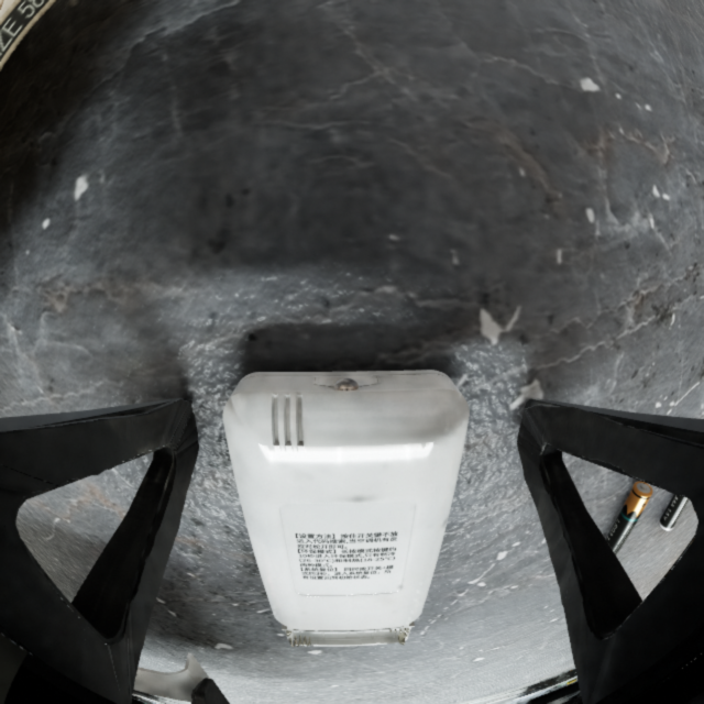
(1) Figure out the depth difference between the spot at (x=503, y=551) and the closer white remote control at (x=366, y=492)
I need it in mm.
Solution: around 39 millimeters
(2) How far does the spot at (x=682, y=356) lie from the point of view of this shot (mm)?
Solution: around 89 millimeters
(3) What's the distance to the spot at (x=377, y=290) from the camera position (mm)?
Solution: around 78 millimeters
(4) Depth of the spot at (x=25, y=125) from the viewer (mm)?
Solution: around 55 millimeters
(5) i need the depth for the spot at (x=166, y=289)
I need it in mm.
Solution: around 75 millimeters
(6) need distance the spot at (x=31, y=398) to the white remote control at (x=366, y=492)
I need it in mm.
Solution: around 115 millimeters
